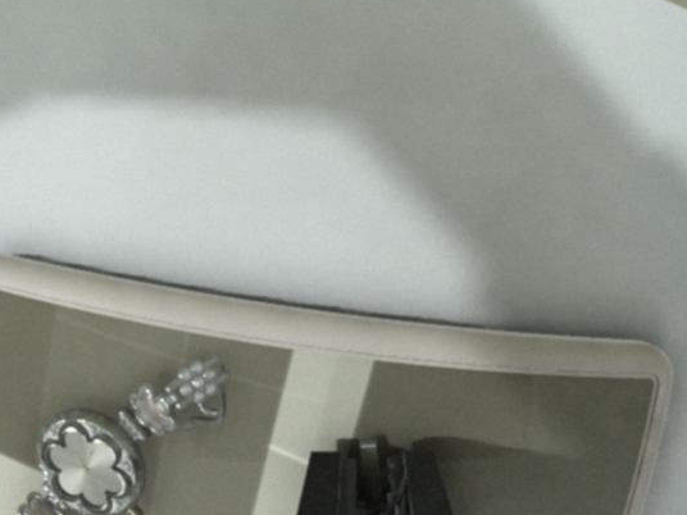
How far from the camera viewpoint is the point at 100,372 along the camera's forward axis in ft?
0.408

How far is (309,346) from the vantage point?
0.123 metres

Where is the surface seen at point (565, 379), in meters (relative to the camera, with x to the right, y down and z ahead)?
(0.052, 0.030, 0.123)

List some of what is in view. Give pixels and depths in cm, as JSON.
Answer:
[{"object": "silver watch", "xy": [73, 450], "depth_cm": 11.8}]

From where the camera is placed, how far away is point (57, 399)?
0.410 ft

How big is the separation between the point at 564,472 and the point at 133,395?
0.336 ft

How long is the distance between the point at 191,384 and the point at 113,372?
0.023 metres

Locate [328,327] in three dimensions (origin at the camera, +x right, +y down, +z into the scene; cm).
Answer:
(-0.3, 1.6, 12.4)

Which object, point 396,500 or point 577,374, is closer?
point 396,500

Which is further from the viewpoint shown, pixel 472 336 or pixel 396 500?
pixel 472 336

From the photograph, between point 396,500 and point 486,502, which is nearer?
point 396,500

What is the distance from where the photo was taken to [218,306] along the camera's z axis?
0.125 meters

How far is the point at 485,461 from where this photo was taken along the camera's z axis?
124 mm

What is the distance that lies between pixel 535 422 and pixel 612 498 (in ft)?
0.109

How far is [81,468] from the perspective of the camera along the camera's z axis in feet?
0.387

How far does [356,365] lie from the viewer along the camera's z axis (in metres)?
0.123

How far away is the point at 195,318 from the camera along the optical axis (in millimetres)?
123

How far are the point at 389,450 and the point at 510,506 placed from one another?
0.034 metres
